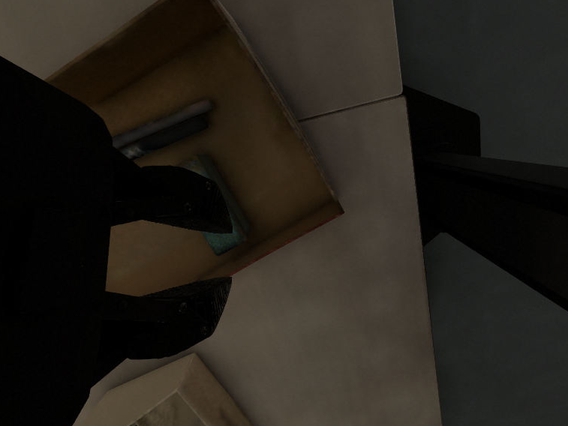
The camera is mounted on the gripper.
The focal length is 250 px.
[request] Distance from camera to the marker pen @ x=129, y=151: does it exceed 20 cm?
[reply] Yep.
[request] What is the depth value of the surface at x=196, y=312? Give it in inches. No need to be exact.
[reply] 5 in.
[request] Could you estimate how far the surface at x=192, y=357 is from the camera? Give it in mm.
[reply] 382 mm.
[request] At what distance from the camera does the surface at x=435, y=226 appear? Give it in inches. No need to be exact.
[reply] 30 in.
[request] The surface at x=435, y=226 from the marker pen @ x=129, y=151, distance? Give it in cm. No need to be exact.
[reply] 80 cm.
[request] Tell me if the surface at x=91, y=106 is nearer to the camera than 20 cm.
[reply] Nope.
